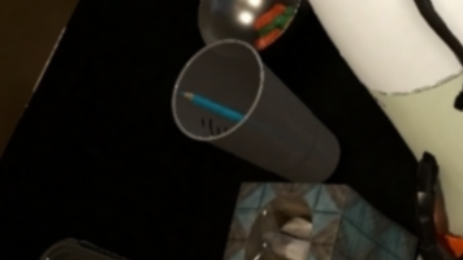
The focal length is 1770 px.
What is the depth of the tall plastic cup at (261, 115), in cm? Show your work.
Real size: about 8.2 cm
Opposite edges: (223, 151), (289, 90)
Apparent size = sqrt((289 - 223)^2 + (151 - 90)^2) = 90 px
Distance = focal length * real size / apparent size = 1770 * 8.2 / 90 = 161.3 cm
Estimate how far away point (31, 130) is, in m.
1.931
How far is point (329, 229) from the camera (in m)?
1.496
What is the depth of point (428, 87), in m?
0.895
